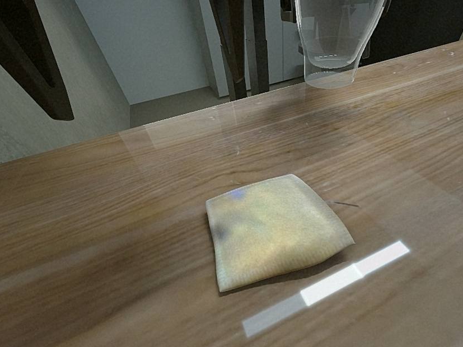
Q: gripper aperture needed for the yellow cloth at (250, 231)?
A: 3.9 inches
Q: Estimate the distance from the camera to the yellow cloth at (250, 231).
A: 7.0 inches
